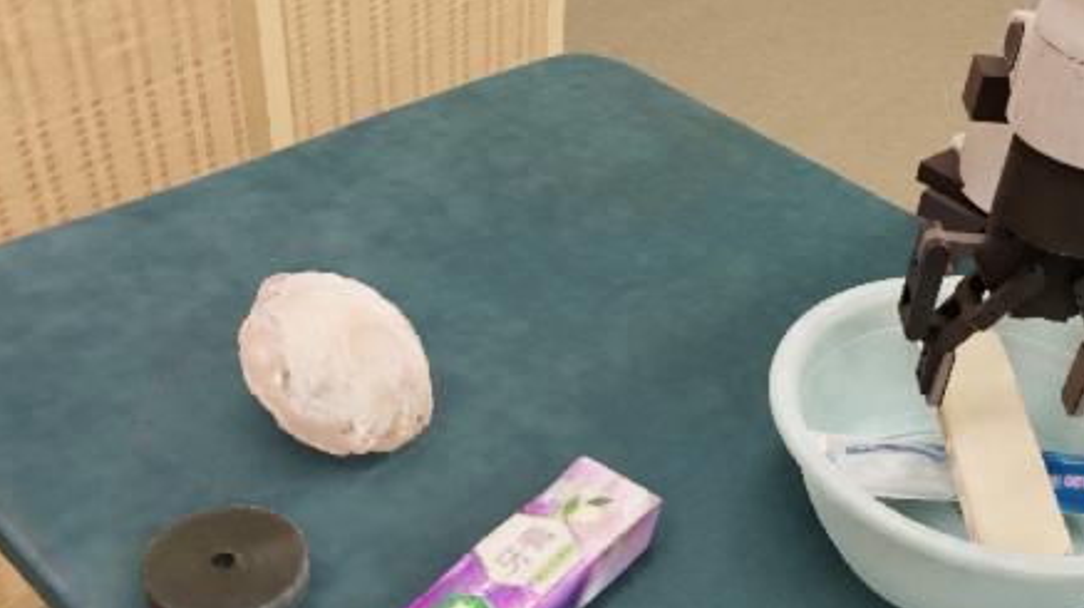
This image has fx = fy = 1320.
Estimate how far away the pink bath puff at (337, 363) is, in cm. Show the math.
Real size ≈ 11.2 cm
Edge pixels: (240, 363), (428, 363)
Size in pixels = 428 - 240 = 188 px
Depth = focal length * real size / size in pixels = 1320 * 11.2 / 188 = 78.6 cm
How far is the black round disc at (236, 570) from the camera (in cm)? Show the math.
Real size ≈ 8.6 cm
Edge pixels: (141, 587), (307, 559)
Size in pixels = sqrt((307 - 141)^2 + (587 - 559)^2) = 168 px
Depth = focal length * real size / size in pixels = 1320 * 8.6 / 168 = 67.6 cm
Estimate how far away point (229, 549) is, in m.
0.72
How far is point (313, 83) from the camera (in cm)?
157.1
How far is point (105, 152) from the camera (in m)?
1.38
